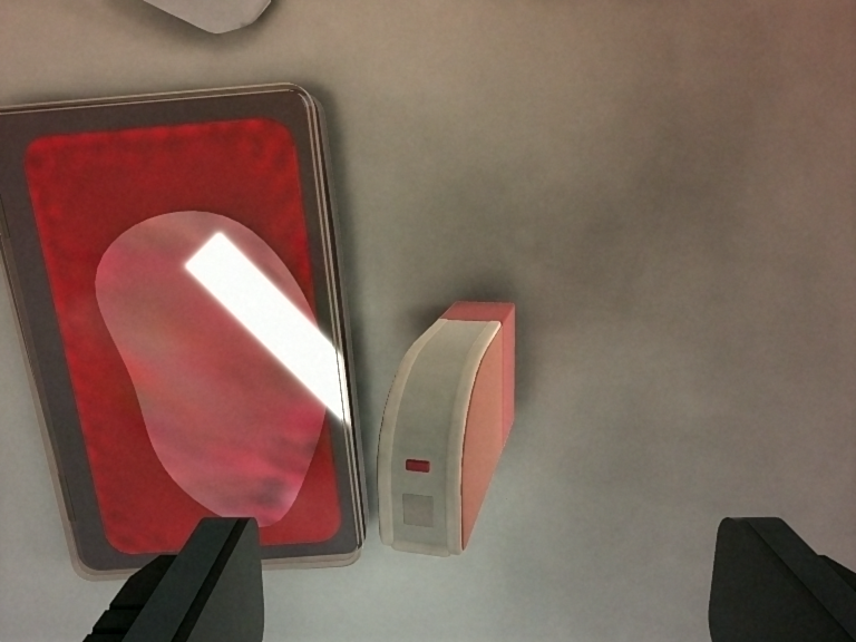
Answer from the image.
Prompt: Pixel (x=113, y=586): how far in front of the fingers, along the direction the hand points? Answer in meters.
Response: 0.091 meters

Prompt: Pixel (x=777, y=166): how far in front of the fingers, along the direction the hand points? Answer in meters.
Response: 0.088 meters

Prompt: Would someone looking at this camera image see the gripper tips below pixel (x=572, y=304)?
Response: yes

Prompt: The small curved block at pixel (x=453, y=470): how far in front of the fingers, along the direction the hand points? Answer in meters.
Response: 0.021 meters

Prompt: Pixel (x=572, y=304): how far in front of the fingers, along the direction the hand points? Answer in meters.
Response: 0.089 meters

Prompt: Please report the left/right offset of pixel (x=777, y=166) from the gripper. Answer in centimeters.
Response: right 8.0 centimeters

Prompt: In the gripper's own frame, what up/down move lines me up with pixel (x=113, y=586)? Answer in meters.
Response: down 0.067 meters

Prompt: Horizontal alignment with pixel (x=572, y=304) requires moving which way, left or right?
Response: right

